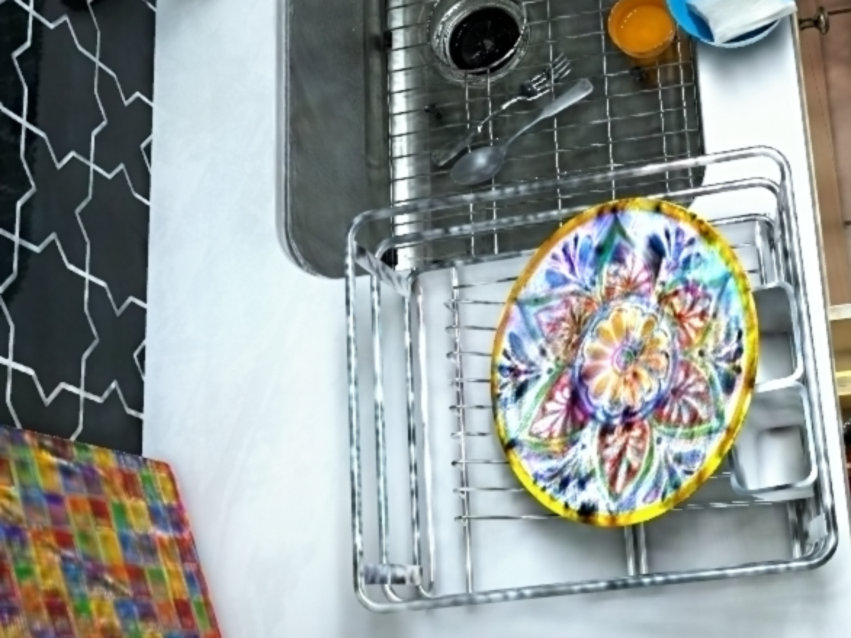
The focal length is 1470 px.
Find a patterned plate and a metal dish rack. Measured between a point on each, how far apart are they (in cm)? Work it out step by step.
Patterned plate: pixel (662, 359), depth ≈ 117.6 cm
Metal dish rack: pixel (824, 535), depth ≈ 109.4 cm
Difference in the image plane ≈ 17.0 cm
Depth difference = 117.6 − 109.4 = 8.2 cm
Total distance = √(difference in the image plane² + depth difference²) = √(17.0² + 8.2²) = 18.9 cm
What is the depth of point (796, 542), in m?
1.187
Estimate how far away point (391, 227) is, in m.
1.634
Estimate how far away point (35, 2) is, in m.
1.308
